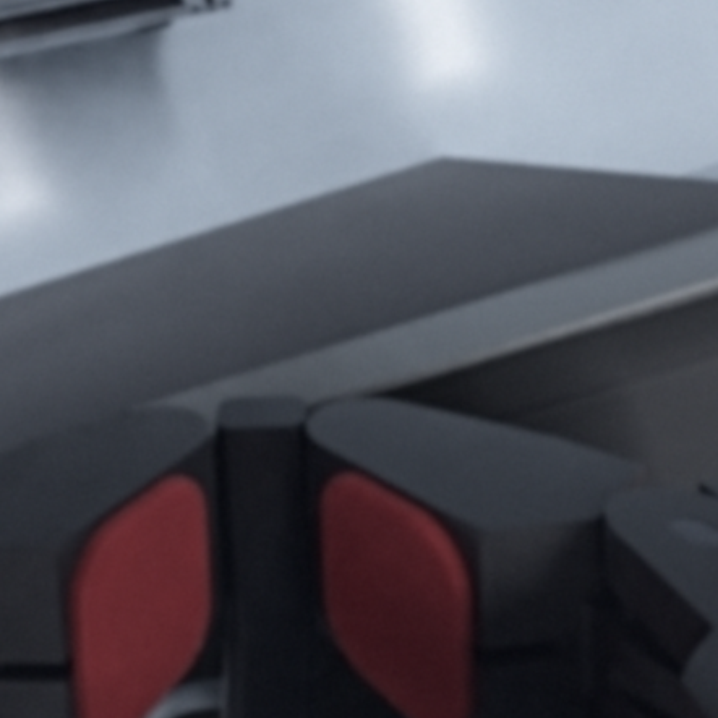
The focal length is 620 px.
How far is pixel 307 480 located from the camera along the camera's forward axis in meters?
0.138

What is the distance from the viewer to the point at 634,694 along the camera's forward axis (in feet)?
0.353

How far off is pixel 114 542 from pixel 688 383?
0.144 meters

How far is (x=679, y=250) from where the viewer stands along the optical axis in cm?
19.6

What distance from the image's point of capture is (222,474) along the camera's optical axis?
13.5 centimetres

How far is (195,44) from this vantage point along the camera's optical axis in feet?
2.323

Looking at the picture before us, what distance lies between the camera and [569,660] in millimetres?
113

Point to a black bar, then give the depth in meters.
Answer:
(256,508), 0.137 meters

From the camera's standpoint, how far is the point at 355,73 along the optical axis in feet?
2.493

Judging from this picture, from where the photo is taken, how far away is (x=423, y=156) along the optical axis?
815 mm

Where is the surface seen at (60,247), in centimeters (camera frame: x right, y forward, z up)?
(-40.2, 76.9, 15.0)

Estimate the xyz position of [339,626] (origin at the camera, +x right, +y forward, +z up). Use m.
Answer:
(-0.006, 0.130, -0.043)
